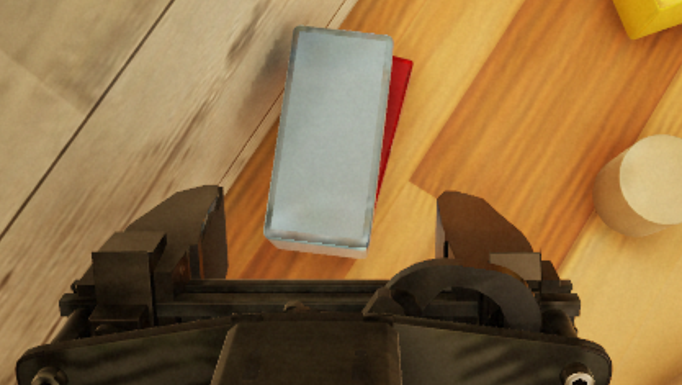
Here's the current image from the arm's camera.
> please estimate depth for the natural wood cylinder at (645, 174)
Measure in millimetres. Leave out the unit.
237
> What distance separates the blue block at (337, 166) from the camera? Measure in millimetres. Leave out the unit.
211
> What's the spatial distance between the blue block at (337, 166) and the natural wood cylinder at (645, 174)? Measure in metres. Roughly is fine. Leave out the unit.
0.10
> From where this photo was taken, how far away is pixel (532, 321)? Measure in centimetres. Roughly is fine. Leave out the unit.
14
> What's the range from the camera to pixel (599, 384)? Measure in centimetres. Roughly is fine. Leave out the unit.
14
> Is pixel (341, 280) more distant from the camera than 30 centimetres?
no
